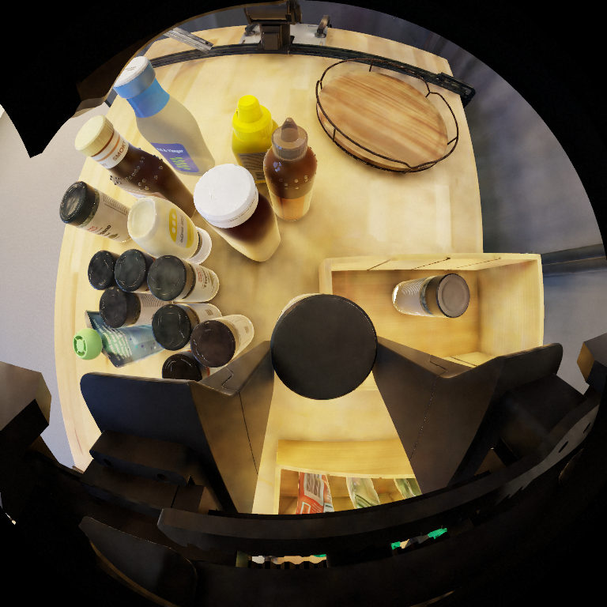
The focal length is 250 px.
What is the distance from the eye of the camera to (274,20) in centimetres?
23.1

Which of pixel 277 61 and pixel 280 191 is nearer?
pixel 280 191

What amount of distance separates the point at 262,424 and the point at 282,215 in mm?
278

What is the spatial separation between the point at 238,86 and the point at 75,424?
72.1 centimetres

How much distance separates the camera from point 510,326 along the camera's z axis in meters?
0.259

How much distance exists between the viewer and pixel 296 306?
95mm

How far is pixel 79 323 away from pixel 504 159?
1.010m

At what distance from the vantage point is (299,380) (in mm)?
96

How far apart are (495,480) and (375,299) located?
1.021ft

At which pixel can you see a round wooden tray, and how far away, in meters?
(408, 129), 0.307 meters

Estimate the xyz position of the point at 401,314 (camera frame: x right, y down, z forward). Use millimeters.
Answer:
(134, 15, 328)

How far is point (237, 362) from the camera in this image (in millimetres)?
79

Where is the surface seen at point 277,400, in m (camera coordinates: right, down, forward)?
(-0.036, 0.134, 0.329)

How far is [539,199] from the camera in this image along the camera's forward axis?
34.3cm

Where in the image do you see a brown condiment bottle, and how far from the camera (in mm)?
[287,201], 256 mm

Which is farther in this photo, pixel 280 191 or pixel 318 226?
pixel 318 226

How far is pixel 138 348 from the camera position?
0.814ft

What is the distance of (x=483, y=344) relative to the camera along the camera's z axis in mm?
319
